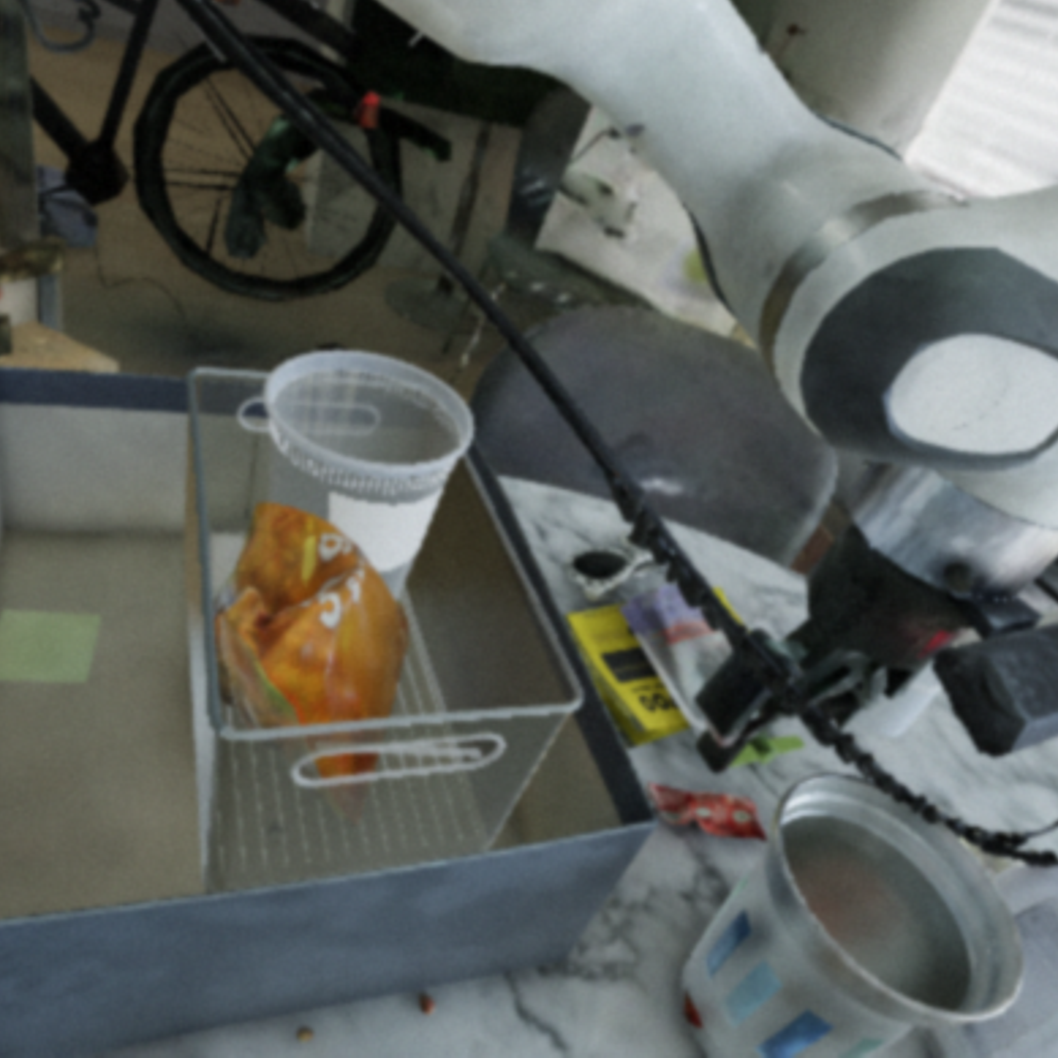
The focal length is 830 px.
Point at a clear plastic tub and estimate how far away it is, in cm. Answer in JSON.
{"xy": [354, 406], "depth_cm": 51.0}
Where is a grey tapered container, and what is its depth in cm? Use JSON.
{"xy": [828, 915], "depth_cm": 38.6}
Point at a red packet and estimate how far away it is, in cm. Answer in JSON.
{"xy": [743, 817], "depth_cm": 46.6}
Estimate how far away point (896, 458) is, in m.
0.320
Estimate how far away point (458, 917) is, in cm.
32.0
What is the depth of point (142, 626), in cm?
47.6
